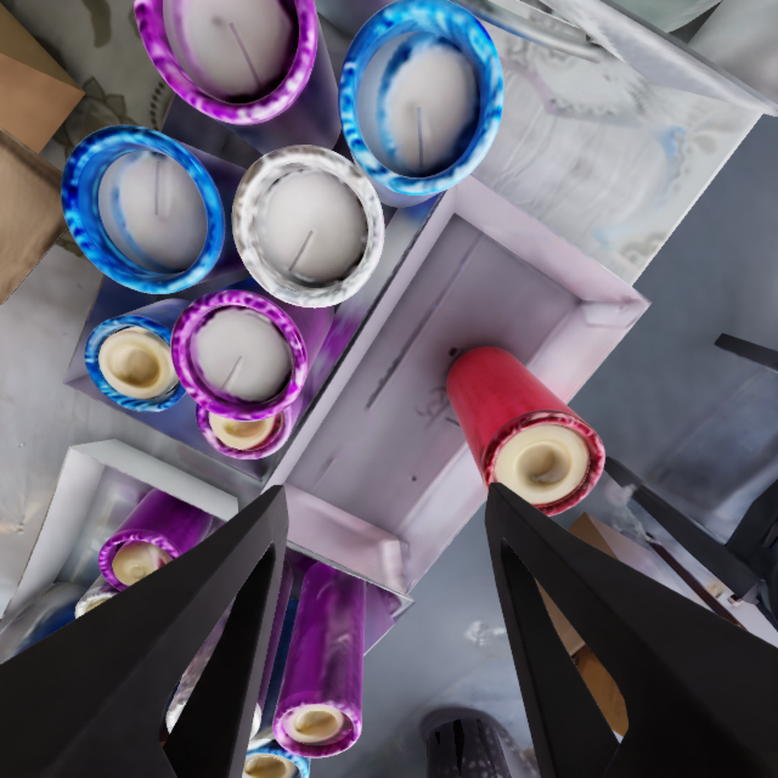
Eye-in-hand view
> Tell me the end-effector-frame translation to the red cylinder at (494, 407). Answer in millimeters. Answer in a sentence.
Using the gripper's own axes, the move from the fingertips to the red cylinder at (494, 407) is 51 mm to the right, 15 mm down and 77 mm forward.
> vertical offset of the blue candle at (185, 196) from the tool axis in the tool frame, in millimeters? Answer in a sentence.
The up/down move of the end effector in its own frame that lines it up with the blue candle at (185, 196) is 74 mm up.
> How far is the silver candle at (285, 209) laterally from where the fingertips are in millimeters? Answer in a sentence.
Measured sideways from the fingers, the position of the silver candle at (285, 209) is 35 mm to the left.
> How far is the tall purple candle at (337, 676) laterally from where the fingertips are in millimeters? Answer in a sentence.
Measured sideways from the fingers, the position of the tall purple candle at (337, 676) is 29 mm to the left.
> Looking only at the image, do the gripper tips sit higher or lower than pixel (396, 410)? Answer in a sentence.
The gripper tips are lower in the image.
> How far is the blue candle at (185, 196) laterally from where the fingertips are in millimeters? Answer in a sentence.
Measured sideways from the fingers, the position of the blue candle at (185, 196) is 69 mm to the left.
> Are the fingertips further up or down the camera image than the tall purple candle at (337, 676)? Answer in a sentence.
In the camera image, the fingertips appear further up.
